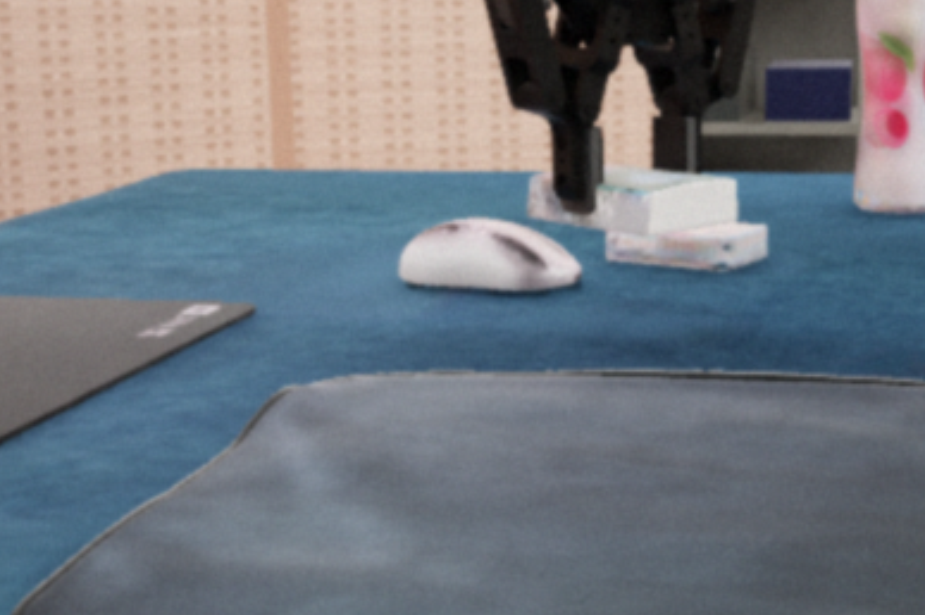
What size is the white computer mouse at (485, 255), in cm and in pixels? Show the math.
Actual span ≈ 8.8 cm
Edges: (403, 255), (569, 255)
Span in pixels = 569 - 403 = 166 px
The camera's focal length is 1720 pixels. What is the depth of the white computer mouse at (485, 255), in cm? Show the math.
Depth = focal length × actual span / span in pixels = 1720 × 8.8 / 166 = 91.2 cm
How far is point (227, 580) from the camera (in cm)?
45.4
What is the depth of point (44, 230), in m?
1.15
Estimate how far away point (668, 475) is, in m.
0.55
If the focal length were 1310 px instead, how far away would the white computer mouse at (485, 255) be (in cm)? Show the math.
Depth = focal length × actual span / span in pixels = 1310 × 8.8 / 166 = 69.4 cm
